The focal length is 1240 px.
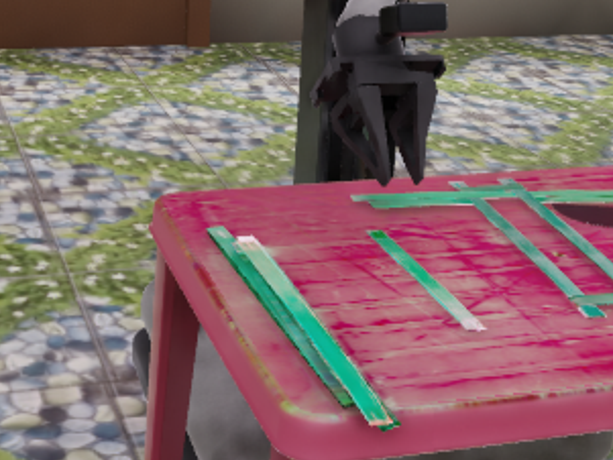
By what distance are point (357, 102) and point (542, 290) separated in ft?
0.685

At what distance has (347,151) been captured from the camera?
1.505m

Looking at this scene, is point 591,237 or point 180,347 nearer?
point 591,237

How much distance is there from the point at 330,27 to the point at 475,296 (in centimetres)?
56.2

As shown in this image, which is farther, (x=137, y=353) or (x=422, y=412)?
(x=137, y=353)

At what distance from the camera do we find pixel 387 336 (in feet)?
2.926

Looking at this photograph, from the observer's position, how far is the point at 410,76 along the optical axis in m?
1.017

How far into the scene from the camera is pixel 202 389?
4.568 feet

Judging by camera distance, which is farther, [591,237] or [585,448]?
[585,448]

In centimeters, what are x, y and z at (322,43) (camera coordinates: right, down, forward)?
(1.9, -22.0, 145.6)

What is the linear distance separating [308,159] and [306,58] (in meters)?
0.126

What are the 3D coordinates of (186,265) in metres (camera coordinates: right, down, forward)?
(-0.098, 0.029, 1.007)

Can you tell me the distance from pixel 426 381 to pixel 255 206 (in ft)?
1.103

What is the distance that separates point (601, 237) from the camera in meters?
1.102

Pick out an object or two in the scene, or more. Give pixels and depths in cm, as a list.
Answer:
- long green strip (367, 410): 76.9 cm

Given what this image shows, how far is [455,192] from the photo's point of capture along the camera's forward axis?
1175 millimetres

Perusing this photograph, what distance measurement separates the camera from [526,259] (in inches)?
41.07

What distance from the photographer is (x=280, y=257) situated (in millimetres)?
1014
